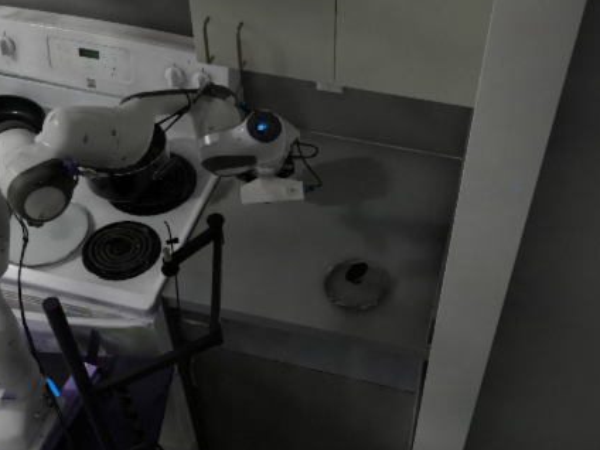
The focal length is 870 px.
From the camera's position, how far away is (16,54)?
234.5 centimetres

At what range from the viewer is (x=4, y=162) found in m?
1.525

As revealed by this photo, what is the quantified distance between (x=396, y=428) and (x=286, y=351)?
37.3cm

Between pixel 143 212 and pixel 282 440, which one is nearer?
pixel 143 212

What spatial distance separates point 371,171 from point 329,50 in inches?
22.30

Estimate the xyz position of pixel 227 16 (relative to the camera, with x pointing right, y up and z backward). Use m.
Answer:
(-0.146, 0.419, -1.780)

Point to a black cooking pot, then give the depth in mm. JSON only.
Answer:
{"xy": [139, 190], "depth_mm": 2187}

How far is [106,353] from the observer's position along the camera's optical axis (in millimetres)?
2169

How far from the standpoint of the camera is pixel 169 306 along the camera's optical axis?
2.053 m

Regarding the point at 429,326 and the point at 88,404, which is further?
the point at 429,326

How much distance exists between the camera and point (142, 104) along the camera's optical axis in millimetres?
1649

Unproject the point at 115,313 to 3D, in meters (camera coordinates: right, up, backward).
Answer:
(-0.430, -0.207, -2.050)

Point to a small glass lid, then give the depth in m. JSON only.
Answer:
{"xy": [345, 292], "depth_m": 1.992}

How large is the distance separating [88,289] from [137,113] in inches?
22.96

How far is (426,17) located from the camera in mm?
1660

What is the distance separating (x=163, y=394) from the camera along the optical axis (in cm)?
204.1

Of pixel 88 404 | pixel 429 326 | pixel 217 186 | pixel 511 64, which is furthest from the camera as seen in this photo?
pixel 217 186

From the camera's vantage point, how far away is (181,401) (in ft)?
7.678

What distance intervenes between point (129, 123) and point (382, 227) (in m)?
0.778
